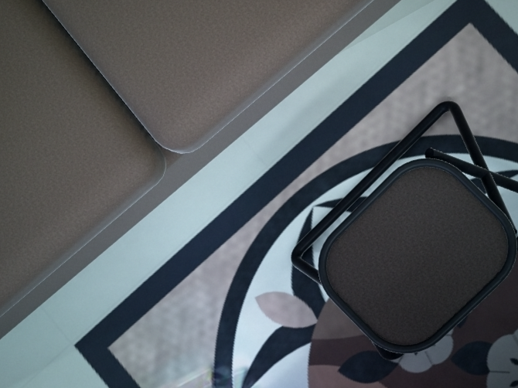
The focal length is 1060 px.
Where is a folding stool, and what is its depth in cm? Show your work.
Pixel: (420, 218)
Endpoints: (346, 315), (491, 171)
Apparent span = √((491 - 346)² + (315 - 171)²) = 204 px
Actual span ≈ 41.2 cm
Depth = focal length × actual span / apparent span = 1060 × 41.2 / 204 = 214.1 cm
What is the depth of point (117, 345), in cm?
239.8
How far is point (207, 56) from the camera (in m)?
1.954
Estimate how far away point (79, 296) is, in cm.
241.8
